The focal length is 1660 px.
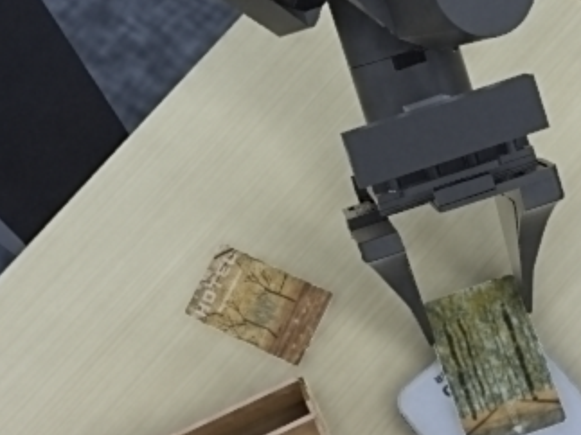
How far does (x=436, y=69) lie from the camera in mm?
808

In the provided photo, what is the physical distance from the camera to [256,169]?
96.5 centimetres

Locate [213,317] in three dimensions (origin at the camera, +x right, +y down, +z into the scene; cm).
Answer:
(-4.4, 5.6, 93.9)

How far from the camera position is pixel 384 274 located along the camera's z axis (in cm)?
83.2

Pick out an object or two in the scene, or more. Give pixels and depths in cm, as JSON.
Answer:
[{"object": "yellow-brown card", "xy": [258, 295], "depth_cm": 93.9}, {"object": "forest card", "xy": [490, 355], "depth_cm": 88.4}]

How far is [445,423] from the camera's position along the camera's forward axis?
879mm

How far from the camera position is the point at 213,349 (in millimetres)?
935

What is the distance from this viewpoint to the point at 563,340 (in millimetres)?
909

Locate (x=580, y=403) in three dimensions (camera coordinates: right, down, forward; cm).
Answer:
(15.3, 9.8, 87.3)

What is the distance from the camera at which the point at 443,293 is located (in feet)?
3.040

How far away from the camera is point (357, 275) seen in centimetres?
93.7

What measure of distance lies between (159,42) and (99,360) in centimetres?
92.3
